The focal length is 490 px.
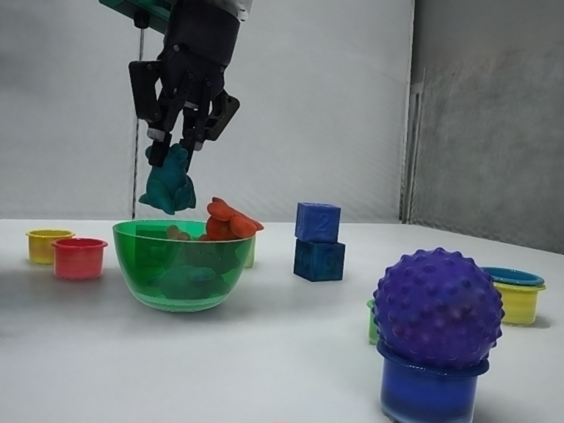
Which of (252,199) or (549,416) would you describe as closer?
(549,416)

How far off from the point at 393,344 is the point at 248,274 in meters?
0.42

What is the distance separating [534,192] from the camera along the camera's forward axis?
4.171 ft

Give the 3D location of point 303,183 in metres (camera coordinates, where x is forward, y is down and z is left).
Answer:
(1.423, -0.081, -0.062)

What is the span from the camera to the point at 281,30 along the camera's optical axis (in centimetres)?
132.7

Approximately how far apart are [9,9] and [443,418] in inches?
43.54

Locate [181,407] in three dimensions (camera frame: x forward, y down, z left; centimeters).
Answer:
(32.4, 12.9, 6.6)

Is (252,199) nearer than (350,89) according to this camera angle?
Yes

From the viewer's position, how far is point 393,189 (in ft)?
5.25

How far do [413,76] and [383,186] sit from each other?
0.40 metres

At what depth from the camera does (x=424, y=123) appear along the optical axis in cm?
160.3

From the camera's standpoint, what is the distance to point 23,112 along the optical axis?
1.05m

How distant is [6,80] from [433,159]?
3.903 feet

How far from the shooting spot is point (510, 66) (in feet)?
4.39

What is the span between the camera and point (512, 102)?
1.33 metres

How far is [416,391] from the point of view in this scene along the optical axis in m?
0.32

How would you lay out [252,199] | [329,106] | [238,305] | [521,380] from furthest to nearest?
1. [329,106]
2. [252,199]
3. [238,305]
4. [521,380]

